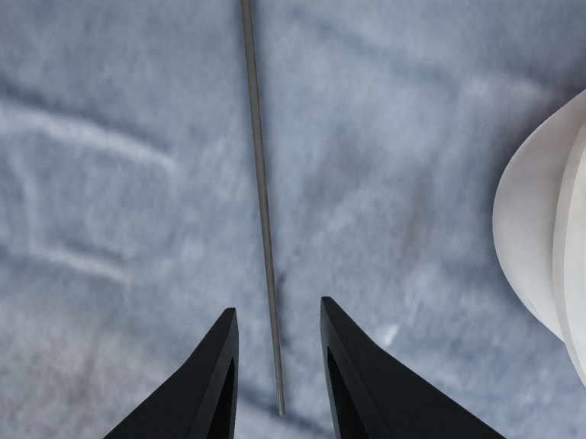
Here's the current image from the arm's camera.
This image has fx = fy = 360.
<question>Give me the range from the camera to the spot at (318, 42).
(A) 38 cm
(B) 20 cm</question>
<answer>(B) 20 cm</answer>
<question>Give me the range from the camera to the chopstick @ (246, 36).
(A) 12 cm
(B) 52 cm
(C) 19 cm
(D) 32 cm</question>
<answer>(C) 19 cm</answer>
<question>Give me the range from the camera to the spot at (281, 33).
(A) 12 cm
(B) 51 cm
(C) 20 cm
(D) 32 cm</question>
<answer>(C) 20 cm</answer>
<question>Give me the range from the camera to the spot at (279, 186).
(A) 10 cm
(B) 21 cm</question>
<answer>(B) 21 cm</answer>
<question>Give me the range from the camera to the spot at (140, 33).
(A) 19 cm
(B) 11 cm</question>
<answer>(A) 19 cm</answer>
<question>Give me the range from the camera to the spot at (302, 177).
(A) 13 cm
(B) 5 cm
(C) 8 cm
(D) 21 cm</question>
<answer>(D) 21 cm</answer>
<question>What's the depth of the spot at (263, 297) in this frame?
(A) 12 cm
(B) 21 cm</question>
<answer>(B) 21 cm</answer>
